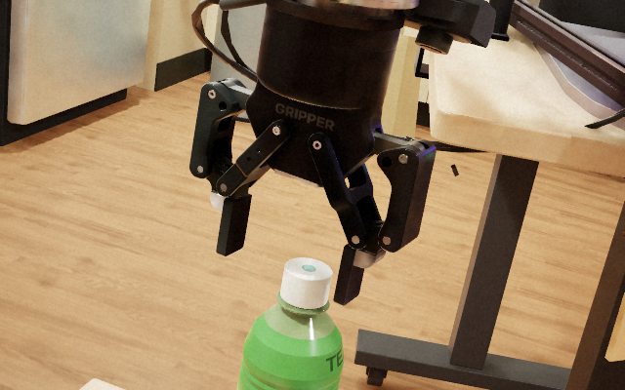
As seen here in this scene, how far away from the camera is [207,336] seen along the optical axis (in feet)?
5.561

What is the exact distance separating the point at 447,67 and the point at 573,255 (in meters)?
1.677

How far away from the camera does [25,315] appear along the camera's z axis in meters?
1.663

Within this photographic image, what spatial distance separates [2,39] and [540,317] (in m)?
1.495

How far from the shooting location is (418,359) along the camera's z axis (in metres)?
1.576

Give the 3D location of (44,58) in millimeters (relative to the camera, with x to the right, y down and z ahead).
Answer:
(-706, -359, 2366)

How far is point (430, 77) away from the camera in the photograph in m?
0.813

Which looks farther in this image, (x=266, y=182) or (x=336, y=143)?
(x=266, y=182)

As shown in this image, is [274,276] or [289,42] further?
[274,276]

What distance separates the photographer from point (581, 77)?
0.791 meters

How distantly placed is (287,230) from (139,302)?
0.531 meters

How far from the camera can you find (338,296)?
518 millimetres

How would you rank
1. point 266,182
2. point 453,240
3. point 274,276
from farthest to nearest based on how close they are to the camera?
point 266,182, point 453,240, point 274,276

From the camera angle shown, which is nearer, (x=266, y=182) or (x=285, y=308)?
(x=285, y=308)

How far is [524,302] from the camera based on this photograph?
80.52 inches

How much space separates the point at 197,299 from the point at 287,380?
1.295 m

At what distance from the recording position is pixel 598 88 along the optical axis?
29.74 inches

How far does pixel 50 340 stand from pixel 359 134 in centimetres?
125.3

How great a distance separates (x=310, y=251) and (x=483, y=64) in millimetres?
1325

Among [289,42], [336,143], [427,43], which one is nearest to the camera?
[289,42]

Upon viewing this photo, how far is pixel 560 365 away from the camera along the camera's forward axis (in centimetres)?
180.9

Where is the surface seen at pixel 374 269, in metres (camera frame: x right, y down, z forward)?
(0.144, 0.173, 2.079)

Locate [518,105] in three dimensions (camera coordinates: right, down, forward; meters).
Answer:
(0.162, -0.070, 0.706)
